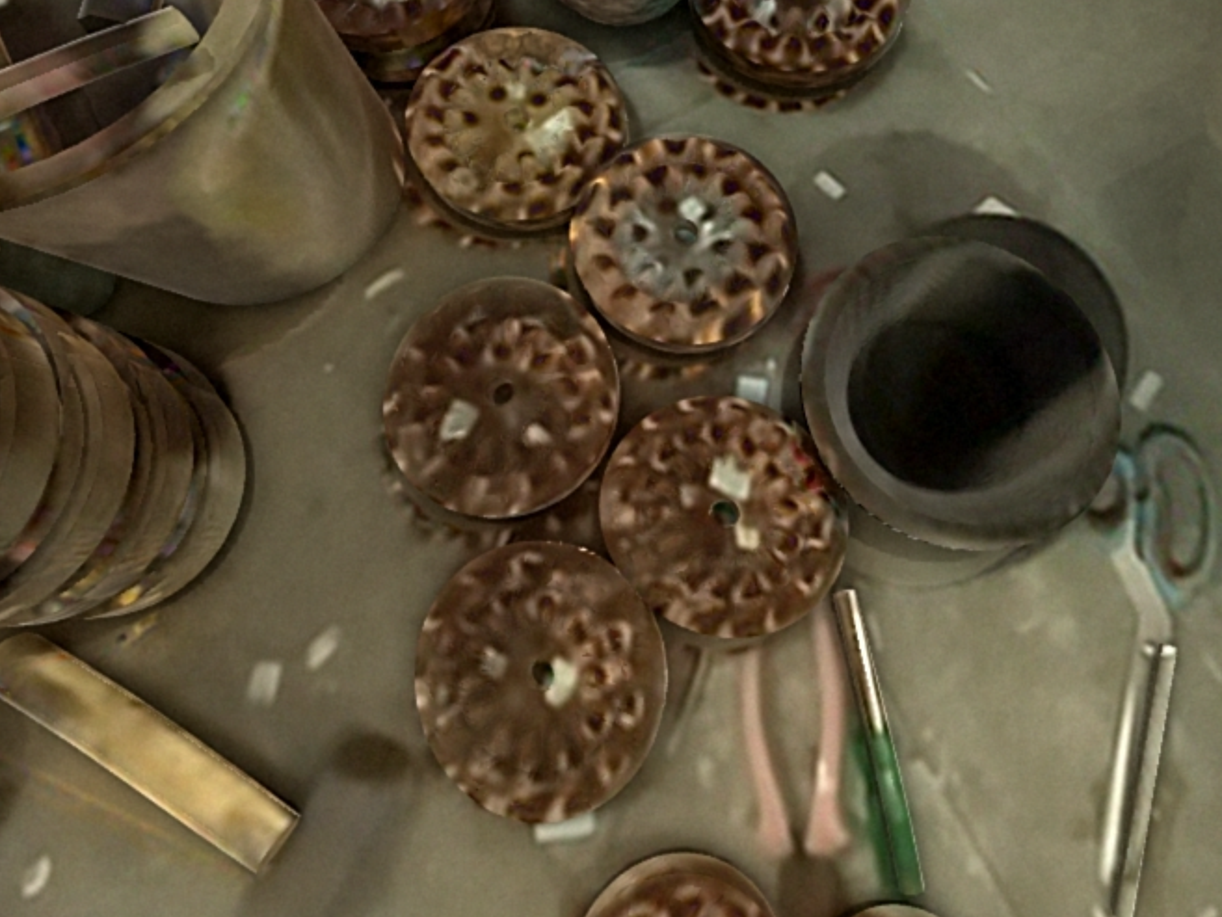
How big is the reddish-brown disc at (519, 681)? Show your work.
Real size ~ 12.1 cm
Edge pixels: (414, 681), (667, 681)
Apparent size = 667 - 414 = 253 px
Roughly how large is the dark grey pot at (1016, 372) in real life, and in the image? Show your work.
Real size ~ 15.7 cm
Edge pixels: (800, 393), (1119, 393)
Apparent size = 1119 - 800 = 319 px
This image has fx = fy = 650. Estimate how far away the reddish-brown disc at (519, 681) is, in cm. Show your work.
Distance = focal length * real size / apparent size = 650 * 12.1 / 253 = 31.1 cm
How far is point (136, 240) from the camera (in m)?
0.278
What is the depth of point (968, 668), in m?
0.342
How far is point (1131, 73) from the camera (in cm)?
42.0
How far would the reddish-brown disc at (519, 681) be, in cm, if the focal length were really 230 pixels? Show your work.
Distance = focal length * real size / apparent size = 230 * 12.1 / 253 = 11.0 cm
